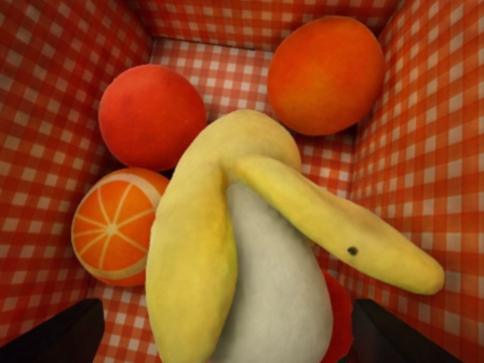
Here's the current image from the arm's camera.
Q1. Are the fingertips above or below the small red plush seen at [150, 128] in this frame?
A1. Below

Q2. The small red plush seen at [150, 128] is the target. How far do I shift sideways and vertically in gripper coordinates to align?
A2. Left 3.7 centimetres; up 4.3 centimetres

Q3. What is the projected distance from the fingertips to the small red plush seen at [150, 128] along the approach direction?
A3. 6.4 centimetres

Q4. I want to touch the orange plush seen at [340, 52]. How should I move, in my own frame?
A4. Right 4.5 centimetres; up 7.5 centimetres; forward 6.6 centimetres

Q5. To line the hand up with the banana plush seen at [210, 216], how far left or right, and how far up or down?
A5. Left 0.5 centimetres; up 2.5 centimetres

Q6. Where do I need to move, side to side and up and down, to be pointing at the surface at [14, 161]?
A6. Left 8.9 centimetres; up 3.1 centimetres

